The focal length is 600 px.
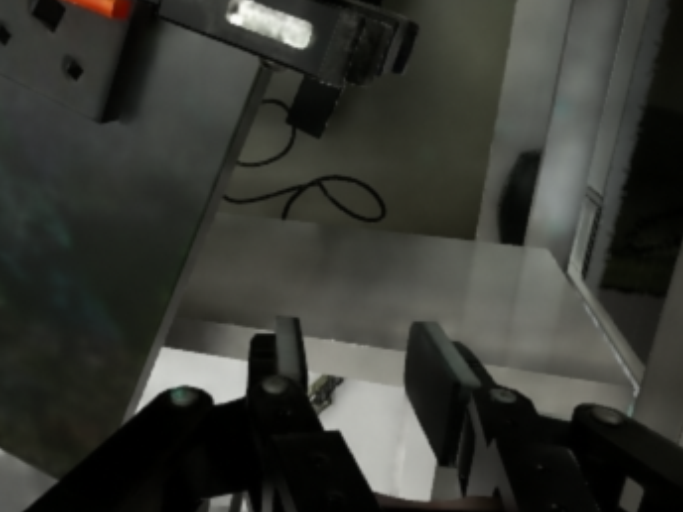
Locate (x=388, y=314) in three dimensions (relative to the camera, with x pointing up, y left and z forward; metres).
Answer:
(-0.029, -0.022, 0.303)

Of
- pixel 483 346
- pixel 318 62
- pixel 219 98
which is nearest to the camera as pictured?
pixel 318 62

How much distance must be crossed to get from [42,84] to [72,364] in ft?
0.35

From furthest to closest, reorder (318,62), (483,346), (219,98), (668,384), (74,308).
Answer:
1. (483,346)
2. (668,384)
3. (74,308)
4. (219,98)
5. (318,62)

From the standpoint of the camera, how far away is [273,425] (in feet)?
0.35

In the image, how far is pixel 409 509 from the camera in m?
0.09

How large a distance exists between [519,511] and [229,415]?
0.06 metres

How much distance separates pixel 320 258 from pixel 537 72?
2.323 feet

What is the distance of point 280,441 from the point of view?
97 mm

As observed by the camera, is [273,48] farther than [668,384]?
No

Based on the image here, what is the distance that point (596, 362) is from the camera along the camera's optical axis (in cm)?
27.8

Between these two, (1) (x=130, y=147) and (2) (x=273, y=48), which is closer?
(2) (x=273, y=48)

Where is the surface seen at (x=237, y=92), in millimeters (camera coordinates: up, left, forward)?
(50, 32, 178)

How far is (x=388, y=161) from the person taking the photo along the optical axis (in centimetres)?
111.8

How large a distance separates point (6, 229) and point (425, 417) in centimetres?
16.0

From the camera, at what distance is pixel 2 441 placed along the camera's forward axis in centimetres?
23.9

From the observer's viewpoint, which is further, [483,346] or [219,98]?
[483,346]

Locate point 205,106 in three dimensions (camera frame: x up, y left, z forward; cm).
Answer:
(4.7, 4.3, 18.0)

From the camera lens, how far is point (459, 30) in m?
1.03

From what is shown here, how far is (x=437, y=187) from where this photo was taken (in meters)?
1.12

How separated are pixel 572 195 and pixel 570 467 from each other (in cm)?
54.3

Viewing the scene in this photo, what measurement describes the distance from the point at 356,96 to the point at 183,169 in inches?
36.96

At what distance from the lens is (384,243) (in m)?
0.41
